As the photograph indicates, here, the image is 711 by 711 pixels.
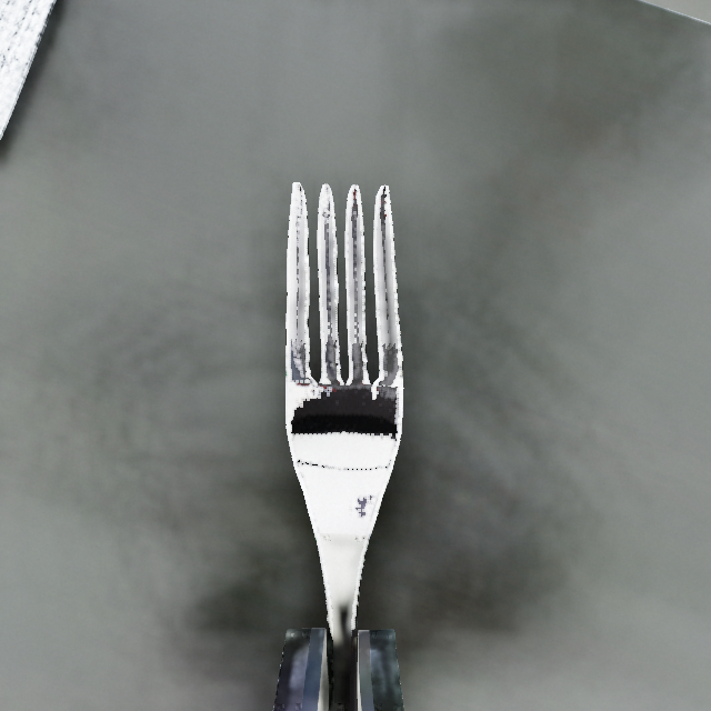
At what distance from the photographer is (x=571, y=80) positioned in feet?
0.576

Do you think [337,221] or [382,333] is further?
[337,221]

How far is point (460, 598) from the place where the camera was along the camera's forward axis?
16.9 centimetres

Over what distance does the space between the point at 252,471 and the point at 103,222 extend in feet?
0.232

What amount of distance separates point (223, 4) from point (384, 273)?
0.095 metres

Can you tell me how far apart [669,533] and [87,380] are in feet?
0.474

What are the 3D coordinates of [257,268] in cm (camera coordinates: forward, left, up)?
(17.3, 2.4, 2.1)

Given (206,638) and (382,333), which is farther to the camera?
(206,638)

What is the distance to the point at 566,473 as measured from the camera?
6.71 inches

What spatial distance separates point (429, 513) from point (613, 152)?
0.325 feet

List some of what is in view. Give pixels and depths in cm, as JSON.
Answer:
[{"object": "silver fork", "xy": [334, 462], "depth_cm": 13.8}]

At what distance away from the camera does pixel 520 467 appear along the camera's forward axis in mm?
170

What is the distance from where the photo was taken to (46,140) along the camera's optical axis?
0.571 feet

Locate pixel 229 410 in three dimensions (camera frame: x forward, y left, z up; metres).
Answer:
(0.171, 0.030, -0.013)

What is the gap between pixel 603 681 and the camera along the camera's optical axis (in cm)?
16.8

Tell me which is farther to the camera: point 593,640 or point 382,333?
point 593,640

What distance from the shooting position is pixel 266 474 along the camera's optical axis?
17.0 cm

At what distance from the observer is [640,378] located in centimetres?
17.2
